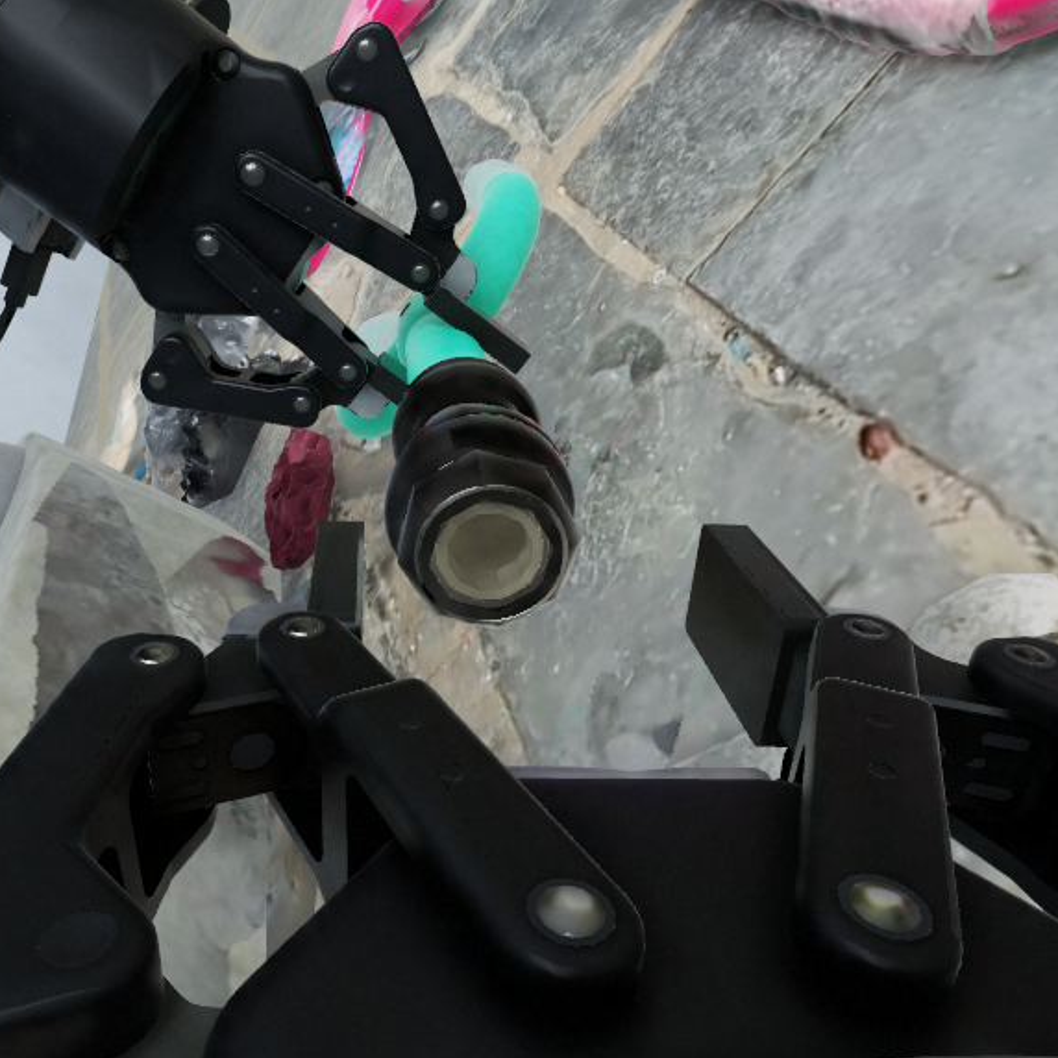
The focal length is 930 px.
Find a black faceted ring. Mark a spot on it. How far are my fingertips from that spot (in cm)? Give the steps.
Where the fingertips would meet: pixel (526, 558), depth ≈ 17.3 cm
Black faceted ring: pixel (439, 496), depth ≈ 16.7 cm
Ahead = object depth − fingertip depth = 16.7 − 17.3 = -0.6 cm
Right of the fingertips ≈ -1.6 cm
Down from the fingertips ≈ -1.1 cm
Distance = √(ahead² + right² + down²) = √((-0.6)² + (-1.6)² + (-1.1)²) = 2.0 cm
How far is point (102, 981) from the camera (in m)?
0.07
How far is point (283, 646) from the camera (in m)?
0.12
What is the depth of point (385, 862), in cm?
8.7
